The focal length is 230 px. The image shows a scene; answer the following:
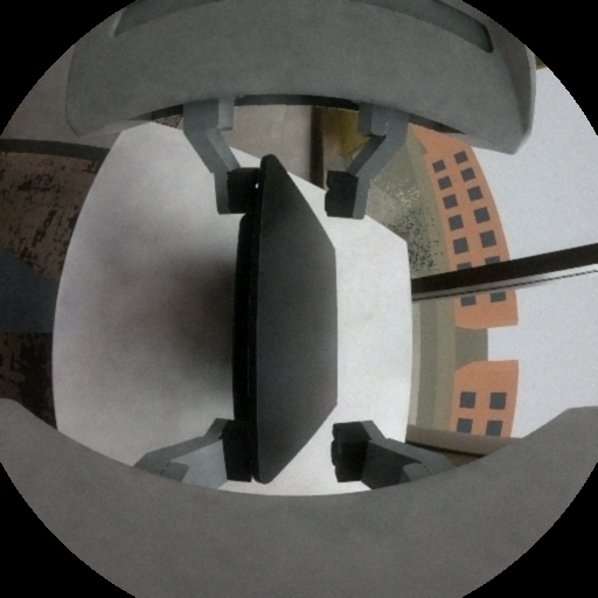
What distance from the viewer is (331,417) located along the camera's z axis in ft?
0.671

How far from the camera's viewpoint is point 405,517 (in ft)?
0.071

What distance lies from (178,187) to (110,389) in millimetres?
146

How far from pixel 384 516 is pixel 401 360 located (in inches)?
11.96

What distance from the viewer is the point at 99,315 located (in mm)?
105

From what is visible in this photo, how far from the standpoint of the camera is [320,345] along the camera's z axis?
0.412 feet

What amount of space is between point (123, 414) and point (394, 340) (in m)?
0.296

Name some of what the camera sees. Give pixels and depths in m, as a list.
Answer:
- black container (296, 325): 0.093 m

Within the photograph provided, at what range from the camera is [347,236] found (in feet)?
0.828

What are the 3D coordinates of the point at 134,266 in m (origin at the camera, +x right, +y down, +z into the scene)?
(-0.104, -0.020, 0.122)

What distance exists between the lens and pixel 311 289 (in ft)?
0.378

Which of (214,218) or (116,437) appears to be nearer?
(116,437)

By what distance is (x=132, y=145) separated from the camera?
0.120 metres

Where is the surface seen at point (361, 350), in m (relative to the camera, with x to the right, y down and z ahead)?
(0.067, 0.056, 0.242)

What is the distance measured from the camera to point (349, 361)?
9.00 inches

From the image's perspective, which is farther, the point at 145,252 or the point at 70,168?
the point at 70,168

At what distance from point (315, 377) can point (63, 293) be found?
0.520 ft

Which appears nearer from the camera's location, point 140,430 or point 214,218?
point 140,430
